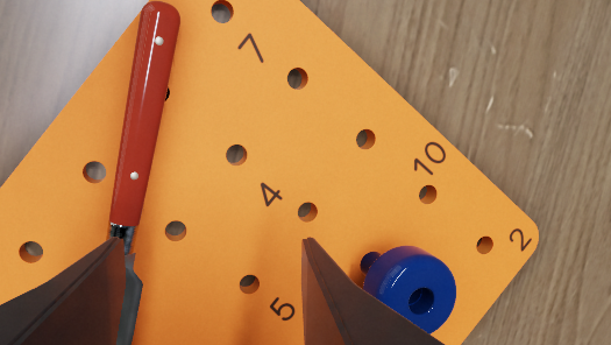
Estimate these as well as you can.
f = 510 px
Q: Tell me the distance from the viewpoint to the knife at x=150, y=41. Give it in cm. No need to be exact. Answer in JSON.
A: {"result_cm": 18}
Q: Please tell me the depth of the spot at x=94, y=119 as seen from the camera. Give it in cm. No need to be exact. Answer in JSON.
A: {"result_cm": 19}
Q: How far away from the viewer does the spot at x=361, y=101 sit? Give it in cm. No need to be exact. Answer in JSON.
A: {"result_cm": 22}
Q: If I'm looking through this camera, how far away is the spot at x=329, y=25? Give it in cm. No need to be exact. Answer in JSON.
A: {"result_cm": 22}
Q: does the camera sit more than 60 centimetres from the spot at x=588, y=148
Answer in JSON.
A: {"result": false}
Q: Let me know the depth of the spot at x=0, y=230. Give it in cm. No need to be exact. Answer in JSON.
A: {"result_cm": 18}
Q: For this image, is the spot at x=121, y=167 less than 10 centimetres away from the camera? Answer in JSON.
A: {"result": false}
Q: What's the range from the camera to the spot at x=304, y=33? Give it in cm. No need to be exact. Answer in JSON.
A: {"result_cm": 21}
